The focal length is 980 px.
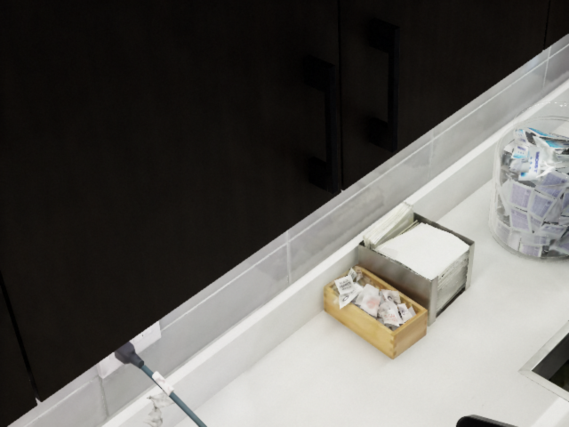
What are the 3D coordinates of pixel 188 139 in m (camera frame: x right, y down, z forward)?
(-0.088, -0.068, 0.894)

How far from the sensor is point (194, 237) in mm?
958

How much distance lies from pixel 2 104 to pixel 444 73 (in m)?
0.609

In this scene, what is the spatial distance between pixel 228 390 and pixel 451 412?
1.249 ft

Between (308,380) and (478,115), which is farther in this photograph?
(478,115)

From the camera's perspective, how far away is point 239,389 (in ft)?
5.561

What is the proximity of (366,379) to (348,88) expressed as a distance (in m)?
0.778

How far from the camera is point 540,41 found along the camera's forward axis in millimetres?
1326

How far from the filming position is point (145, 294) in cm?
93.9

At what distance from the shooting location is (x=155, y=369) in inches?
61.68

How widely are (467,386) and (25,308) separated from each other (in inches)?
40.06

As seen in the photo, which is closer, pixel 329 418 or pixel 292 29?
pixel 292 29

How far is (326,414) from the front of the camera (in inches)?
64.58

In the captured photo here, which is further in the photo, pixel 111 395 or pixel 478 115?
pixel 478 115

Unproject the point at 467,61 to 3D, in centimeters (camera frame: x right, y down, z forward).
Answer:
(22.4, -18.6, 120.6)

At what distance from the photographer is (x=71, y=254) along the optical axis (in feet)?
2.776

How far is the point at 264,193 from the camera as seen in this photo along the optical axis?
1.012 metres

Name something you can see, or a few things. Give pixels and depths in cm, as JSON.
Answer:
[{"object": "power cord", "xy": [197, 420], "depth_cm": 138.0}, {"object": "metal napkin holder", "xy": [427, 290], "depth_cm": 173.9}]
